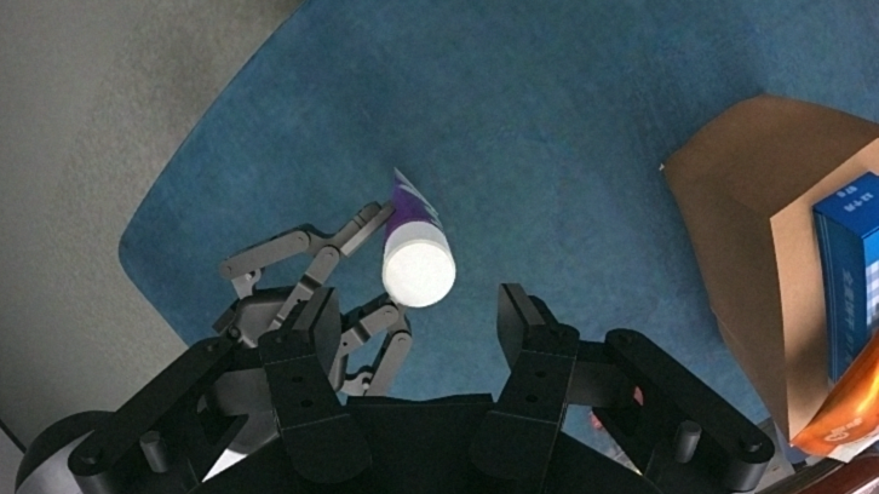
the cardboard box located at [762, 179] in-plane gripper correction (cm) = right: 21.7 / up: 4.8
left-right and up-down from the tool axis to the surface at [741, 124] (cm) = right: 25.6 / up: 8.6
fingers to the cardboard box located at [762, 179] forward along the gripper's axis (cm) = 7.2
the surface at [803, 264] left or right of hand = right
end effector lateral offset to the surface at [787, 211] (cm) = right: 20.7
